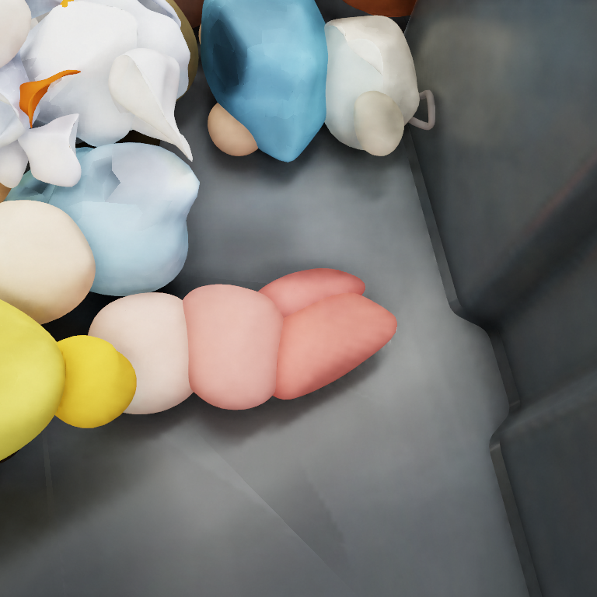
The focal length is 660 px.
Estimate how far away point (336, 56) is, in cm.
17.0
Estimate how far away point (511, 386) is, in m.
0.169
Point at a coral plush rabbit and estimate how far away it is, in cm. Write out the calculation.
Position in the image: (269, 323)
Edges: (236, 286), (253, 407)
Apparent span = √((253 - 236)² + (407 - 286)²) = 122 px
Actual span ≈ 2.7 cm
Distance from the camera = focal length · actual span / apparent span = 660 · 2.7 / 122 = 14.6 cm
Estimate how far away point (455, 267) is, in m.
0.175
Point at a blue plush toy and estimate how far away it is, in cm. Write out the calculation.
Position in the image: (266, 102)
Edges: (206, 81), (416, 81)
Apparent span = 416 - 206 = 210 px
Actual span ≈ 5.5 cm
Distance from the camera = focal length · actual span / apparent span = 660 · 5.5 / 210 = 17.3 cm
